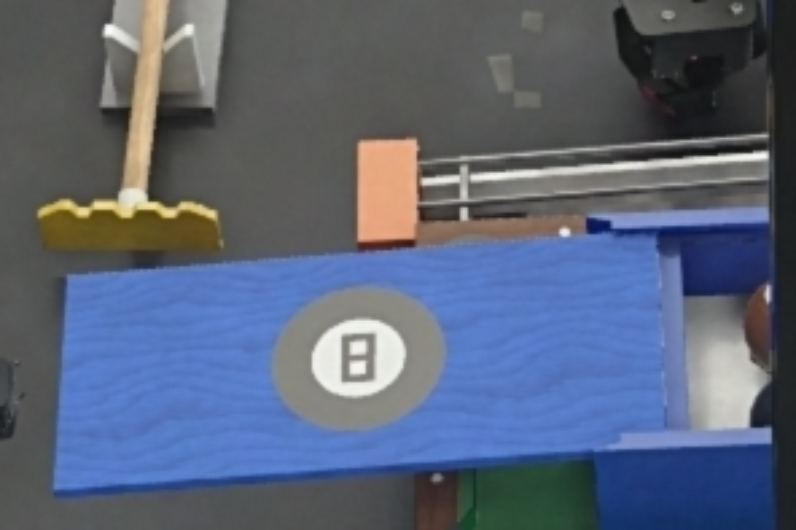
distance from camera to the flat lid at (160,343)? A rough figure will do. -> ~1.3m
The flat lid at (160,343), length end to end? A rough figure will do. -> ~0.2m
